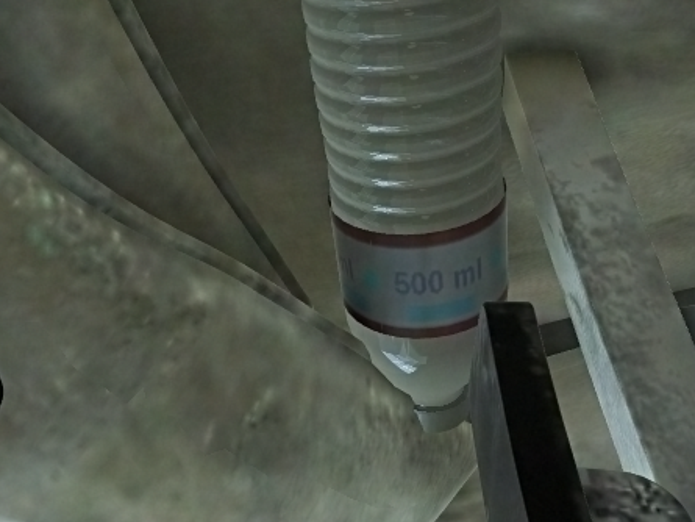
Looking at the white chair at (613,288) and the point at (142,28), the one further back is the white chair at (613,288).
The estimated depth of the water bottle at (391,77) from the camera is twenty-three centimetres.
Measured from the camera, the closer of the point at (531,347) and the point at (199,49) is the point at (531,347).
